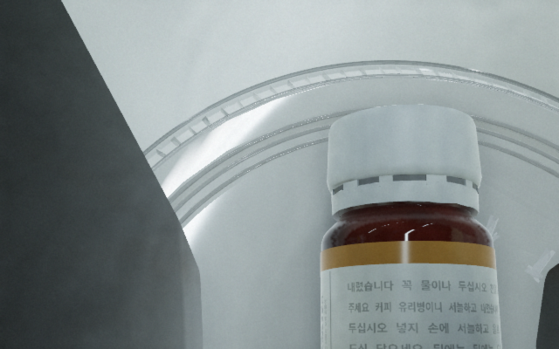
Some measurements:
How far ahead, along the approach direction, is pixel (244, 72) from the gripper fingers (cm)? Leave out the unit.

4

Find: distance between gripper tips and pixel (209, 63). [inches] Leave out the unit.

2

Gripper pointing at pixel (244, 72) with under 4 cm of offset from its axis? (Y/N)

Y

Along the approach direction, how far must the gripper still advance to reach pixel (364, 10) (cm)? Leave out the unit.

5

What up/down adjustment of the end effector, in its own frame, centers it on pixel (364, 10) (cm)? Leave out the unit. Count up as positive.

3

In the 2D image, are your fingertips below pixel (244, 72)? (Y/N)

Y

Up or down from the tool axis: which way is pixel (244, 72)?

up

